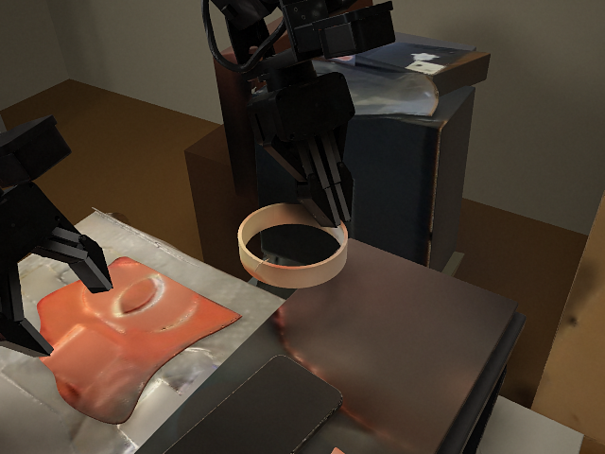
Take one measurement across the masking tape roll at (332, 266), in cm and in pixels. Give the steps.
Physical size ≈ 9.6 cm
Edge pixels: (239, 245), (346, 245)
Size in pixels = 346 - 239 = 107 px
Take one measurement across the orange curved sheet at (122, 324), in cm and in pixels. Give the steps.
Physical size ≈ 19.2 cm
Edge pixels: (56, 384), (172, 280)
Size in pixels = √((172 - 56)² + (384 - 280)²) = 156 px
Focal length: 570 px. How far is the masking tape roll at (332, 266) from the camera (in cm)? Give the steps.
Depth = focal length · physical size / size in pixels = 570 · 9.6 / 107 = 51.1 cm
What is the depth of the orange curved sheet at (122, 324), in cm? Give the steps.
Depth = focal length · physical size / size in pixels = 570 · 19.2 / 156 = 70.2 cm
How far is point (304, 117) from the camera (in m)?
0.494
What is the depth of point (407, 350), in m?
0.500
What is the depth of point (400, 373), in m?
0.481
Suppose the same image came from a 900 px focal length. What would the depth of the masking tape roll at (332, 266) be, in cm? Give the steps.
Depth = focal length · physical size / size in pixels = 900 · 9.6 / 107 = 80.7 cm
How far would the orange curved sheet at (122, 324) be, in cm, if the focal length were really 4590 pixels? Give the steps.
Depth = focal length · physical size / size in pixels = 4590 · 19.2 / 156 = 564.9 cm
